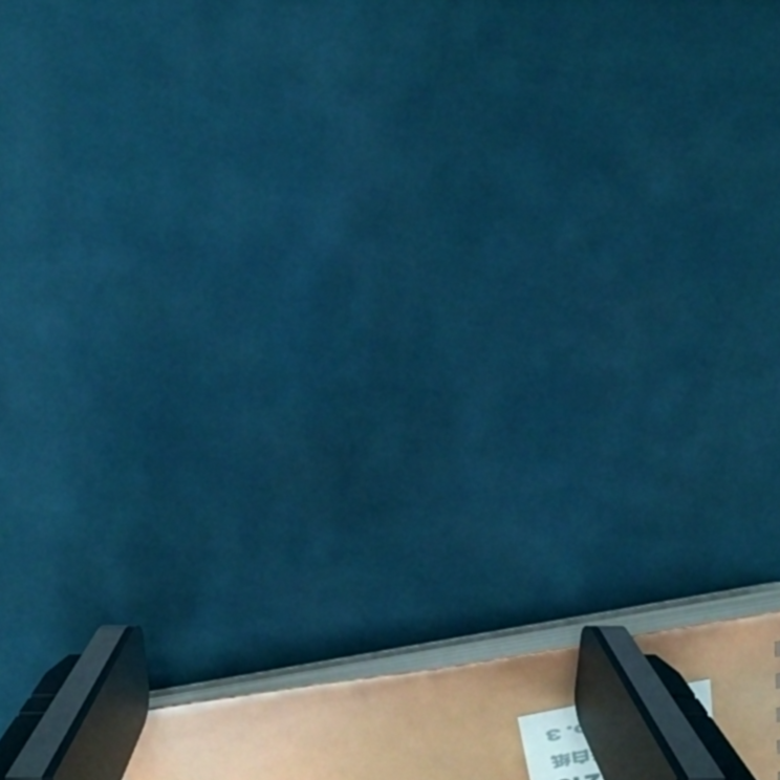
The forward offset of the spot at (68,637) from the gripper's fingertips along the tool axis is 0.006 m.
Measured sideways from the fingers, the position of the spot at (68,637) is 0.063 m left.
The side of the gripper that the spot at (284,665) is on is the left.
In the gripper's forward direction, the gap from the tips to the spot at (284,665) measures 0.005 m.
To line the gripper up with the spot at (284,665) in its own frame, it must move 0.009 m down.
